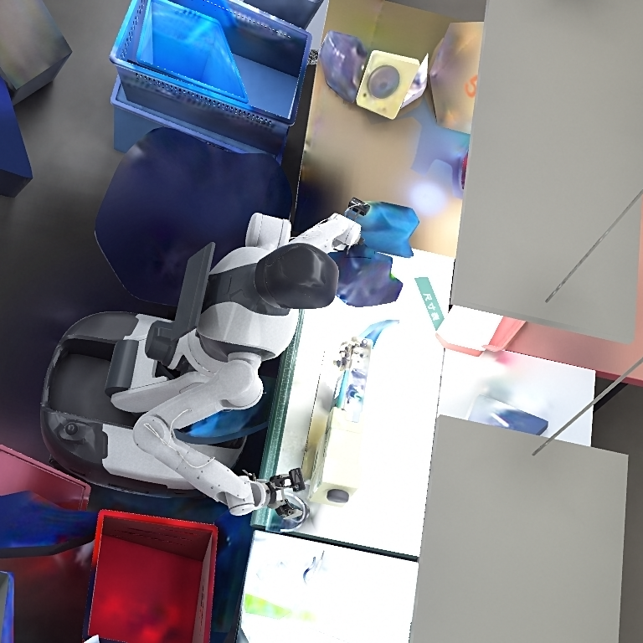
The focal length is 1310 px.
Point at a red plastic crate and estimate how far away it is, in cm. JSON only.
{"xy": [160, 575], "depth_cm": 441.8}
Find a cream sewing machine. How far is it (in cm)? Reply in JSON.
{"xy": [321, 470], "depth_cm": 402.8}
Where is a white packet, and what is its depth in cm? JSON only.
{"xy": [416, 90], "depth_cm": 476.6}
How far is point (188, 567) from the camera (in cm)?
444.8
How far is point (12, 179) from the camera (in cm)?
496.3
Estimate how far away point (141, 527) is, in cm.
430.1
